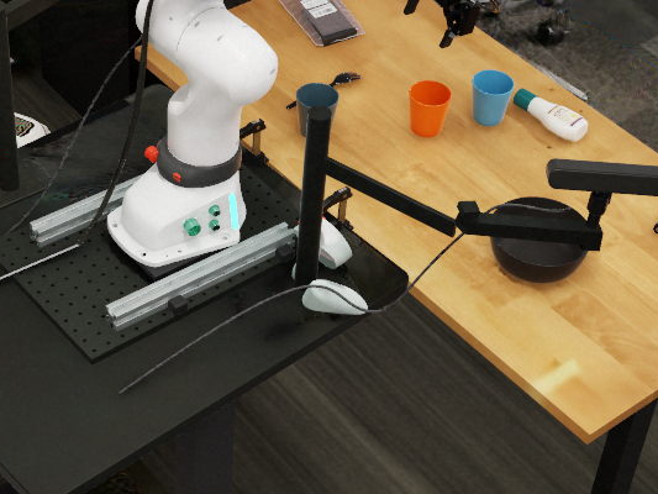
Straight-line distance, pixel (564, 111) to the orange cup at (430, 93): 0.25 m.
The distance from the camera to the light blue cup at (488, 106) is 2.90 m.
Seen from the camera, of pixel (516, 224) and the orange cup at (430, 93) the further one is the orange cup at (430, 93).
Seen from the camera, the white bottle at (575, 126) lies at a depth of 2.90 m.
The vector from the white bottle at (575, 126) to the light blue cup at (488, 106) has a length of 0.16 m.
